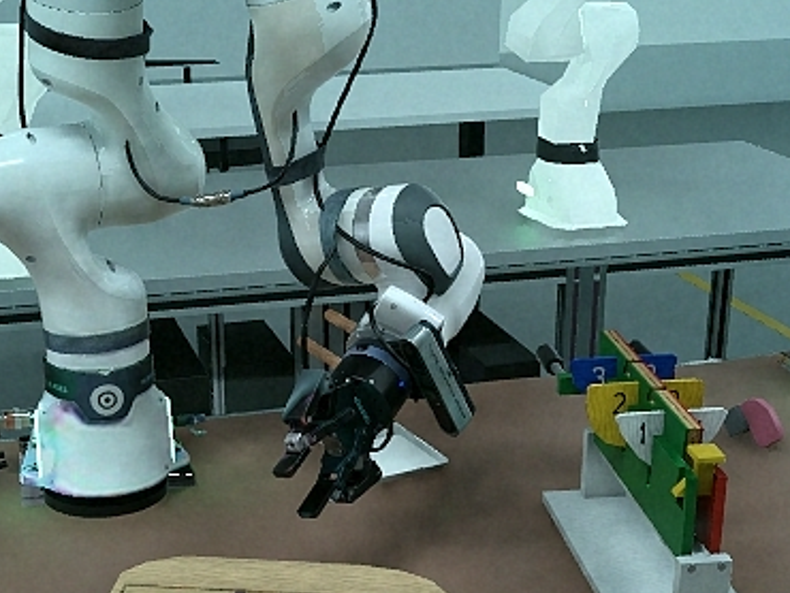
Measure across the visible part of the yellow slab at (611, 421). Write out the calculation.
True size: about 6.2 cm
Edge pixels: (611, 383), (611, 443)
Size in pixels = 443 - 383 = 60 px
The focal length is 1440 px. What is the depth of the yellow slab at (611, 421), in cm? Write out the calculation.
Depth = focal length * true size / size in pixels = 1440 * 6.2 / 60 = 148.8 cm
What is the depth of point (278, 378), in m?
2.686
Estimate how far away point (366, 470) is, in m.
1.388
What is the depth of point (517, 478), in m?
1.659
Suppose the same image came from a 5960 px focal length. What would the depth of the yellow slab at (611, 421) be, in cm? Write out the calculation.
Depth = focal length * true size / size in pixels = 5960 * 6.2 / 60 = 615.9 cm
